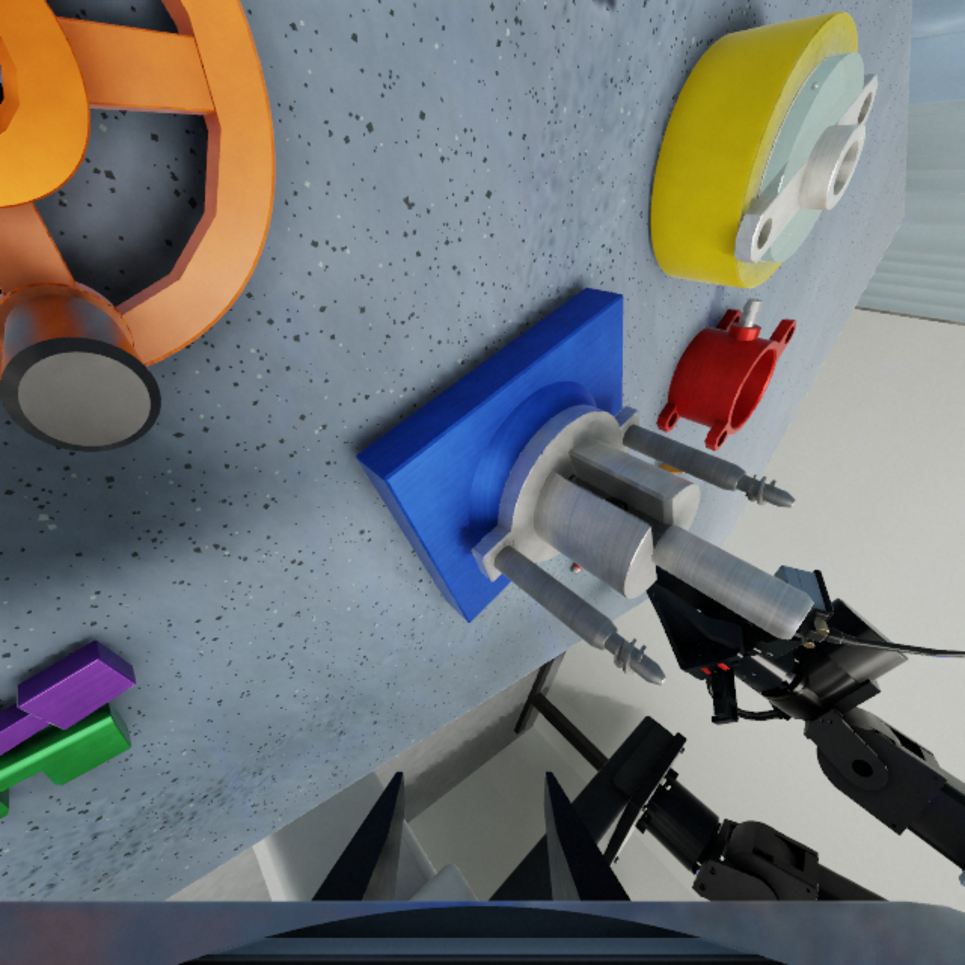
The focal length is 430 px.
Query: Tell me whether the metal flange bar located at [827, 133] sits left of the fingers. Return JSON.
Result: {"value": false}
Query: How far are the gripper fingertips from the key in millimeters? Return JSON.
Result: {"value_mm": 122}
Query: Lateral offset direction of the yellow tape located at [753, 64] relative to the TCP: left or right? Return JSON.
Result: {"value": "right"}
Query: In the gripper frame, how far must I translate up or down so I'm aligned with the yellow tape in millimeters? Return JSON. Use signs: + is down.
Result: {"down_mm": -214}
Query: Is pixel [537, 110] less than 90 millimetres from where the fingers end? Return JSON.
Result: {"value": false}
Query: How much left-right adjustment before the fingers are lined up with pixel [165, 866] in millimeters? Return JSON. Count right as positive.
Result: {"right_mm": -142}
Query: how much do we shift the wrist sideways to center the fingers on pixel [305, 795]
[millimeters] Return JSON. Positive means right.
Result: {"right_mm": -100}
